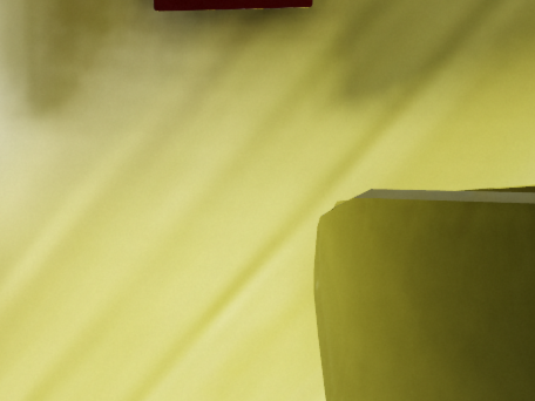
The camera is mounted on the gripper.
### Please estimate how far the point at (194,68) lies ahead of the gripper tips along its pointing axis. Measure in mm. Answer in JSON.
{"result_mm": 29}

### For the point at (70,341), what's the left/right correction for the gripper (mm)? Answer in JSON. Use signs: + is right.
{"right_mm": -13}

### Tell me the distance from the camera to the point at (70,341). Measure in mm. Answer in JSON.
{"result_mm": 130}

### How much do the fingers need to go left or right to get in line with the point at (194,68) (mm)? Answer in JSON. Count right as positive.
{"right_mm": 6}

